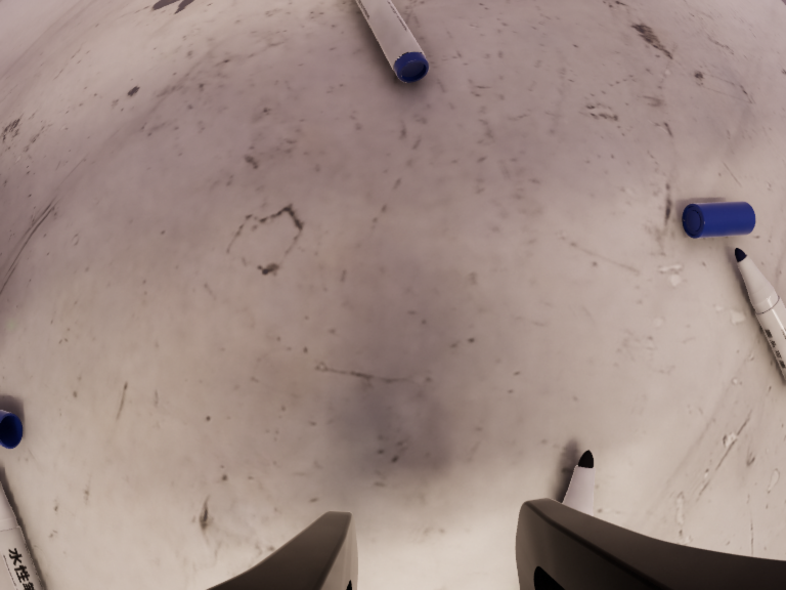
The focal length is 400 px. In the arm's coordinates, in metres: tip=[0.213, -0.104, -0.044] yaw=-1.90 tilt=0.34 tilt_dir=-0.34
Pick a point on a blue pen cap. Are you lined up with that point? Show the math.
Blue pen cap: at (738, 221)
Spot straight below the gripper: (421, 495)
Offset right in the image ≈ 0.122 m
Offset up in the image ≈ 0.083 m
Image right, in the arm's axes = (cos(yaw), sin(yaw)) = (cos(-1.90), sin(-1.90)) = (-0.323, -0.946)
Image up, in the arm's axes = (-sin(yaw), cos(yaw)) = (0.946, -0.323)
Move = offset right × image right + offset up × image up = 0.122 × (-0.323, -0.946) + 0.083 × (0.946, -0.323) = (0.039, -0.142) m
Goal = tip + move = (0.213, -0.104) + (0.039, -0.142) = (0.252, -0.246) m
Distance to move = √(0.039² + (-0.142)²) = 0.147 m
Lined up (within 0.02 m)? 0.147 ≥ 0.02, so no
